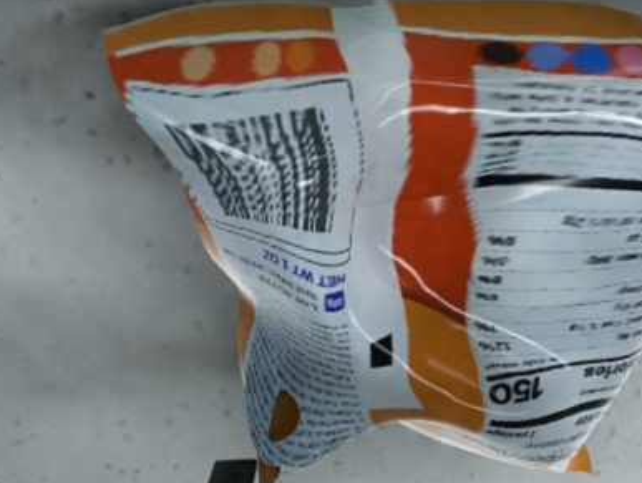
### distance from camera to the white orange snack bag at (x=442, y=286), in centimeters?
Looks like 18.8 cm.

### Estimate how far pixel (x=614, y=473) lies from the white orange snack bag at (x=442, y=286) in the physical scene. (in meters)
approx 0.125 m

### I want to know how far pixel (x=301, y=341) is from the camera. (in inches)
7.7 in.

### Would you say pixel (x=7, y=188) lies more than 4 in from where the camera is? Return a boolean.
True

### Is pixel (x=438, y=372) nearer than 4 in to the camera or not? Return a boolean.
False

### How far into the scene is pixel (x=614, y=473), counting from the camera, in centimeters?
Looks like 27.7 cm.

